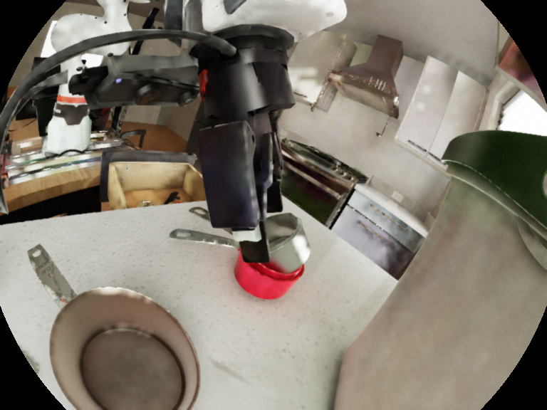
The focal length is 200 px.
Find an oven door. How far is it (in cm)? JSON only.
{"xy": [293, 180], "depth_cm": 163.2}
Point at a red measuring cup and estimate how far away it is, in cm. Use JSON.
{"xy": [270, 290], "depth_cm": 18.1}
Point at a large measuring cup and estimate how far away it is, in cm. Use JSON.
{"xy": [107, 356], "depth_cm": 7.4}
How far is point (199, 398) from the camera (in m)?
0.08
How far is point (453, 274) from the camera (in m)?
0.07
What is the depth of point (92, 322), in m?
0.08
